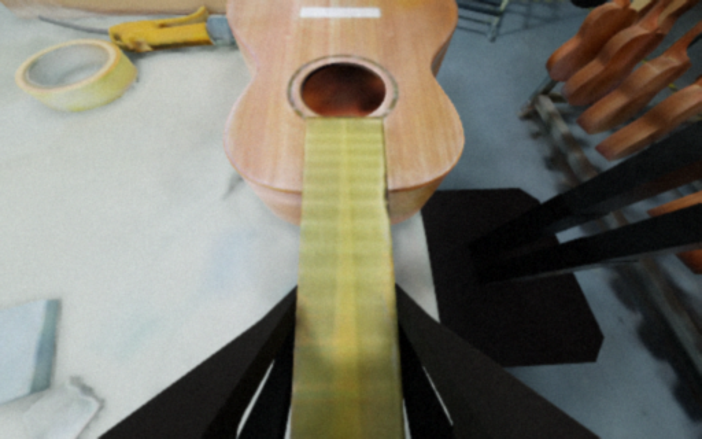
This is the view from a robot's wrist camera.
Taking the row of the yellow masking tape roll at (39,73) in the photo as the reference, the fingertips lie below it.
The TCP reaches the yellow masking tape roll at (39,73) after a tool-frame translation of 0.334 m left, 0.127 m up and 0.196 m forward.
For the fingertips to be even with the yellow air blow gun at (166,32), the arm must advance 0.250 m.
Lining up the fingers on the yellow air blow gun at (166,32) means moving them 0.220 m left and 0.179 m up.
